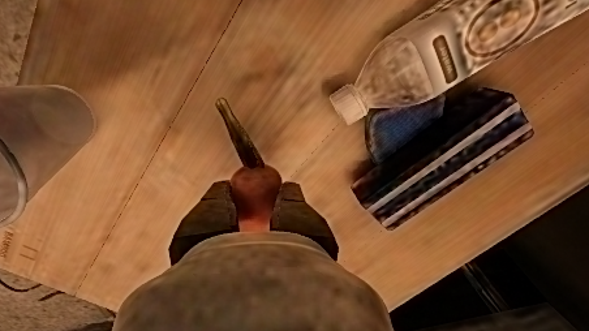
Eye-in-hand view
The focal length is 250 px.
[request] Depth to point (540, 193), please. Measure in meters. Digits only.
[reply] 0.364
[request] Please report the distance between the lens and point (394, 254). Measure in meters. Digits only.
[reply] 0.390
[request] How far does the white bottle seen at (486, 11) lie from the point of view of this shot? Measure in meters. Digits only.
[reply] 0.200
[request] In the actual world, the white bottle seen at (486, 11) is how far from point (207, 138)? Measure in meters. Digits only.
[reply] 0.254
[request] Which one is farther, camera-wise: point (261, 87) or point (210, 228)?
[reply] point (261, 87)
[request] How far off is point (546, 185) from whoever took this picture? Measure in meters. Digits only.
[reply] 0.359
